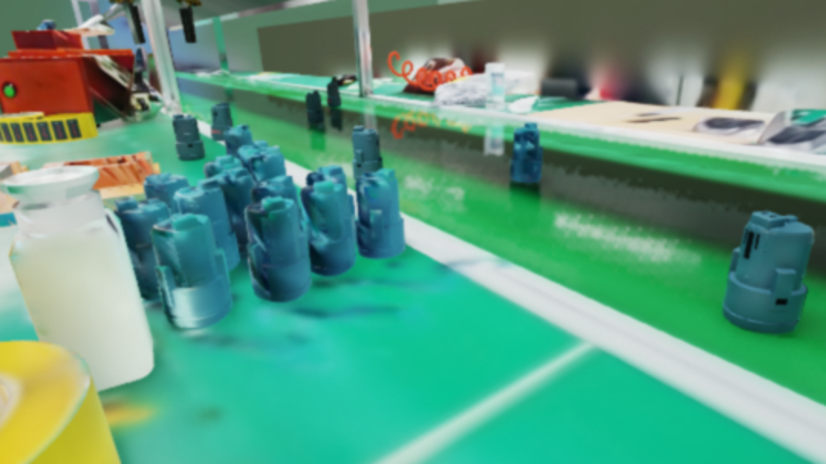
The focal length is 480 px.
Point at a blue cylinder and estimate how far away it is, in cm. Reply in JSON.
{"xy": [759, 279], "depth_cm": 31.2}
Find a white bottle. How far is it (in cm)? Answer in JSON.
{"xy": [80, 288], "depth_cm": 25.6}
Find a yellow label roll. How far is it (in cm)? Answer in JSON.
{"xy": [39, 129], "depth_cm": 103.2}
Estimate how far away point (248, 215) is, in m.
0.349
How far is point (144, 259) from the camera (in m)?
0.357
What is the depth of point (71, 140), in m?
1.062
